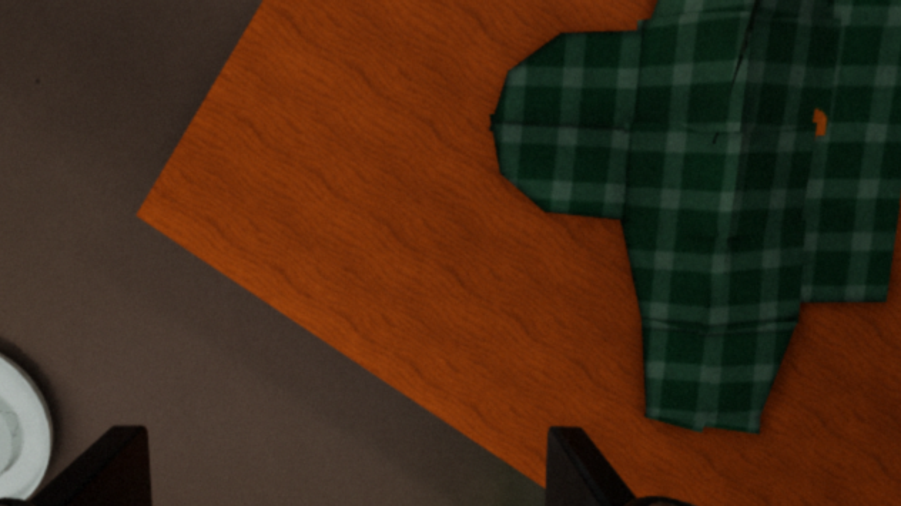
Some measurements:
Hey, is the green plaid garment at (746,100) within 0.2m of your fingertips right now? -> No
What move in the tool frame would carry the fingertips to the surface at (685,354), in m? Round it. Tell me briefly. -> Move 0.24m to the right, 0.07m down and 0.36m forward.
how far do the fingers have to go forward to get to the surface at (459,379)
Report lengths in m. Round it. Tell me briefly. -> About 0.38m.
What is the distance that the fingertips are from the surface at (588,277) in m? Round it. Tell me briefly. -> Approximately 0.41m.
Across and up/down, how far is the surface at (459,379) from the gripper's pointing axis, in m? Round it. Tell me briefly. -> Move the gripper 0.07m to the right and 0.10m down.
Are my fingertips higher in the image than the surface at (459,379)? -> No.
